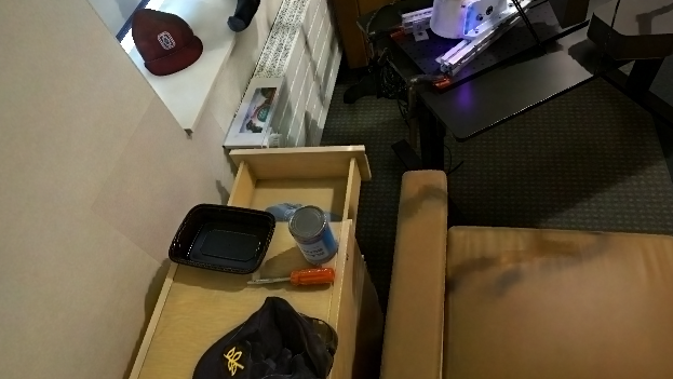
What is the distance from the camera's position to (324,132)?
2.13 m

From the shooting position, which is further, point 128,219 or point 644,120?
point 644,120

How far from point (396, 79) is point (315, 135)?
658 millimetres

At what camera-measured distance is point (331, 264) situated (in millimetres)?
883

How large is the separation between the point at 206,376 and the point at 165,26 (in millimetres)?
1023

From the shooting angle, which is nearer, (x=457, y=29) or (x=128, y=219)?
(x=128, y=219)

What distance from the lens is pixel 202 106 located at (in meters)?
1.20

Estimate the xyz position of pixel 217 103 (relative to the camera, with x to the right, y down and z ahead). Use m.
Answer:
(-0.356, -0.261, 1.308)

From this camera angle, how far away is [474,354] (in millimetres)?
985

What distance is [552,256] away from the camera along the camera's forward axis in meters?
1.06

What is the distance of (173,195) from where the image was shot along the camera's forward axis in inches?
43.91

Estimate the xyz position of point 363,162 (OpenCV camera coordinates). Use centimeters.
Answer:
(7.6, -7.4, 117.0)

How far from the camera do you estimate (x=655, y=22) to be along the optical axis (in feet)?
3.08

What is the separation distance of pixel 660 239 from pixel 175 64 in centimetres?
143.2

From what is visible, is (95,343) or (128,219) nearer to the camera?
(95,343)

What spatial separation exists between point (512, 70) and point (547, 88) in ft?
0.34

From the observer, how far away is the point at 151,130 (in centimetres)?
103.4
